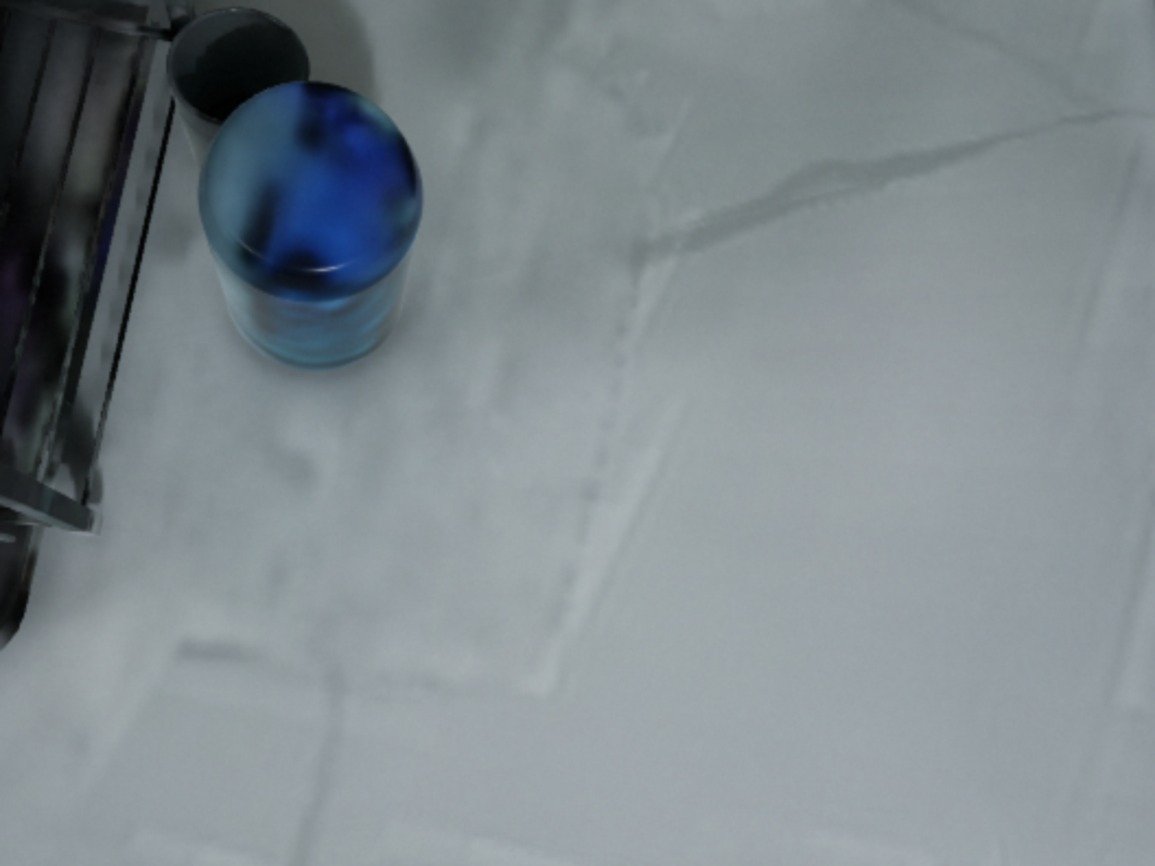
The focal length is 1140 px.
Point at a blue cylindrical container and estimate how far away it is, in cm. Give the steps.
Position in the image: (329, 276)
Edge pixels: (212, 256), (424, 191)
Apparent span = √((424 - 212)² + (256 - 191)²) = 222 px
True span ≈ 8.1 cm
Depth = focal length · true span / apparent span = 1140 · 8.1 / 222 = 41.6 cm
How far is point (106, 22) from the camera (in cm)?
50.7
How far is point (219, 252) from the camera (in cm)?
42.0
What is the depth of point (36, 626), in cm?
47.1
